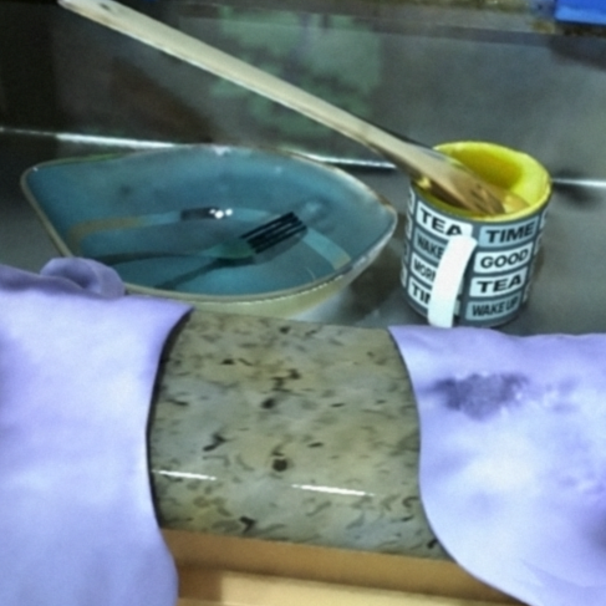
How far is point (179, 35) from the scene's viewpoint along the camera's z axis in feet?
2.070

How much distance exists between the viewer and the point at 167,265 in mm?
635

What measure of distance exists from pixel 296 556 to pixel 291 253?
0.271 metres

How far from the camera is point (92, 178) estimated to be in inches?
25.23

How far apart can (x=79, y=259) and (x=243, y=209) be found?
0.245 m

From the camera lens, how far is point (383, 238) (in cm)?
55.6

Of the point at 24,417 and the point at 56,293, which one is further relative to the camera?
the point at 56,293

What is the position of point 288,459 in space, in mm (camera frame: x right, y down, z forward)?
(-5, 54, 325)

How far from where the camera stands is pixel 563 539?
296 mm

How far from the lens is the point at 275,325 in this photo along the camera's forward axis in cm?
38.2

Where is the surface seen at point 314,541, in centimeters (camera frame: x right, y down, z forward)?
(0.4, 8.3, 32.4)

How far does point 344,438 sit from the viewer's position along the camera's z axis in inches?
13.08

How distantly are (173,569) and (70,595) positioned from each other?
1.39 inches

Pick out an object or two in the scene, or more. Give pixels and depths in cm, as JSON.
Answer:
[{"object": "wooden spatula", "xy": [451, 186], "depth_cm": 56.7}]

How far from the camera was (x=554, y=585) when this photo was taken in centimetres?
29.5

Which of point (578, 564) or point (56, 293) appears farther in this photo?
point (56, 293)

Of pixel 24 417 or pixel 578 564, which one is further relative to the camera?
pixel 24 417

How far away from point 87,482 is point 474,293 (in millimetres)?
321
